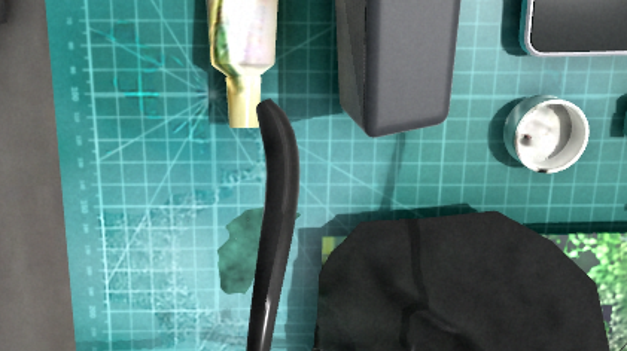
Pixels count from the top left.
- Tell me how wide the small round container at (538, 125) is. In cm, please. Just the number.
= 3.4
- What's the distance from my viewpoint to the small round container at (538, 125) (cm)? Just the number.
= 32.6
